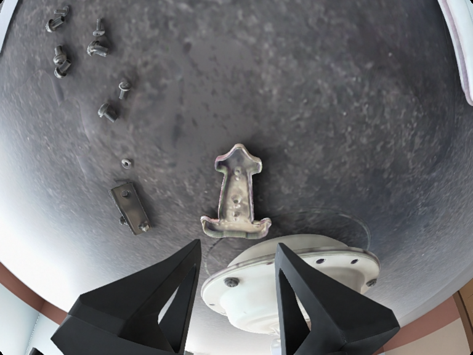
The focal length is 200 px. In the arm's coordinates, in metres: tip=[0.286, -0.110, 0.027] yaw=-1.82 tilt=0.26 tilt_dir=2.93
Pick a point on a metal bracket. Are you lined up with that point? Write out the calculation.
Metal bracket: at (238, 157)
Spot straight below the gripper: (240, 192)
Offset right in the picture ≈ -0.002 m
Offset up in the picture ≈ 0.029 m
Picture right, in the arm's axes = (cos(yaw), sin(yaw)) = (cos(-1.82), sin(-1.82)) = (-0.247, -0.969)
Picture up, in the arm's axes = (-sin(yaw), cos(yaw)) = (0.969, -0.247)
Move = offset right · picture right + offset up · picture up = -0.002 · (-0.247, -0.969) + 0.029 · (0.969, -0.247) = (0.029, -0.005) m
Target = tip + move = (0.286, -0.110) + (0.029, -0.005) = (0.315, -0.115) m
Distance to move = √(0.029² + (-0.005)²) = 0.029 m
Lined up (within 0.02 m)? 0.029 ≥ 0.02, so no
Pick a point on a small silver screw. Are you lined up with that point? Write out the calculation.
Small silver screw: at (101, 51)
Spot straight below the gripper: (240, 192)
Offset right in the picture ≈ -0.090 m
Offset up in the picture ≈ 0.108 m
Picture right, in the arm's axes = (cos(yaw), sin(yaw)) = (cos(-1.82), sin(-1.82)) = (-0.247, -0.969)
Picture up, in the arm's axes = (-sin(yaw), cos(yaw)) = (0.969, -0.247)
Move = offset right · picture right + offset up · picture up = -0.090 · (-0.247, -0.969) + 0.108 · (0.969, -0.247) = (0.127, 0.061) m
Target = tip + move = (0.286, -0.110) + (0.127, 0.061) = (0.413, -0.049) m
Distance to move = √(0.127² + 0.061²) = 0.141 m
Lined up (within 0.02 m)? 0.141 ≥ 0.02, so no
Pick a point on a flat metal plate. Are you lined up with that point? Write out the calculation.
Flat metal plate: at (130, 203)
Spot straight below the gripper: (240, 192)
Offset right in the picture ≈ -0.097 m
Offset up in the picture ≈ -0.019 m
Picture right, in the arm's axes = (cos(yaw), sin(yaw)) = (cos(-1.82), sin(-1.82)) = (-0.247, -0.969)
Picture up, in the arm's axes = (-sin(yaw), cos(yaw)) = (0.969, -0.247)
Move = offset right · picture right + offset up · picture up = -0.097 · (-0.247, -0.969) + (-0.019) · (0.969, -0.247) = (0.006, 0.099) m
Target = tip + move = (0.286, -0.110) + (0.006, 0.099) = (0.292, -0.011) m
Distance to move = √(0.006² + 0.099²) = 0.099 m
Lined up (within 0.02 m)? 0.099 ≥ 0.02, so no
